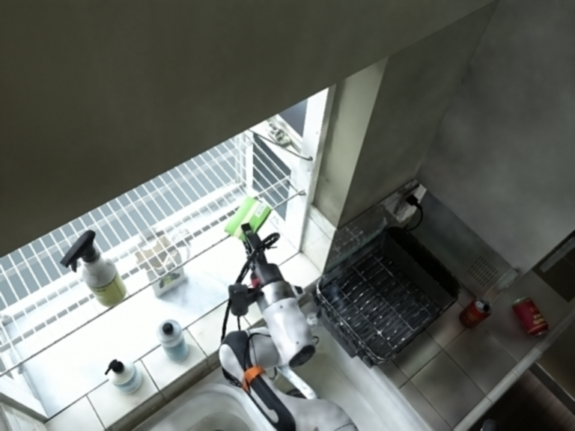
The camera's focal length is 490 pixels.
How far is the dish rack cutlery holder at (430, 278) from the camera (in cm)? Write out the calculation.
Physical size ≈ 29.4 cm
Edge pixels: (385, 232), (453, 300)
Apparent size = √((453 − 385)² + (300 − 232)²) = 96 px
Distance = focal length × physical size / apparent size = 490 × 29.4 / 96 = 150.1 cm
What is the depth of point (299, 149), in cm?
133.1
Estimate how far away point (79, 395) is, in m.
1.306
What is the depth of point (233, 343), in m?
1.061
